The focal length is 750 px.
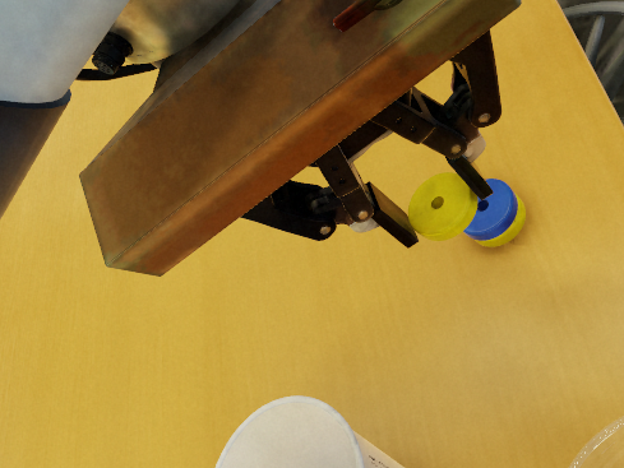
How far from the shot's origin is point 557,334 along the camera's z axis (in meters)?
0.406

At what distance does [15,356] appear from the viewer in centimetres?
73.2

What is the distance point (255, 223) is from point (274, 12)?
402 millimetres

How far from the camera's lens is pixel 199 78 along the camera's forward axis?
8.49 inches

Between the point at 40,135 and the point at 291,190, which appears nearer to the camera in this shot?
the point at 40,135

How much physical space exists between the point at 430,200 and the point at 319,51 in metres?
0.201

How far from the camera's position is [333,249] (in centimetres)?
53.8

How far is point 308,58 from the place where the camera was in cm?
19.8

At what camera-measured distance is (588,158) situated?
44.4 centimetres

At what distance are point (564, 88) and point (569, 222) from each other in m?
0.099

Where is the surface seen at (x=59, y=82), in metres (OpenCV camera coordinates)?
(-0.044, -0.027, 0.131)

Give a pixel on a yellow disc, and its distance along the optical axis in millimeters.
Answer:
[430,203], 384 millimeters

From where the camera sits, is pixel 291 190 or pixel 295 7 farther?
pixel 291 190

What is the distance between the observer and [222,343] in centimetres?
56.3

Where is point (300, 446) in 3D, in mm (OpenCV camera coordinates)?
(-6, 111, 387)

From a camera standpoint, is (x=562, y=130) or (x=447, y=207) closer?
(x=447, y=207)

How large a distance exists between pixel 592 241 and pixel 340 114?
0.266m

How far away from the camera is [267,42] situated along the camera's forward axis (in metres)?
0.206
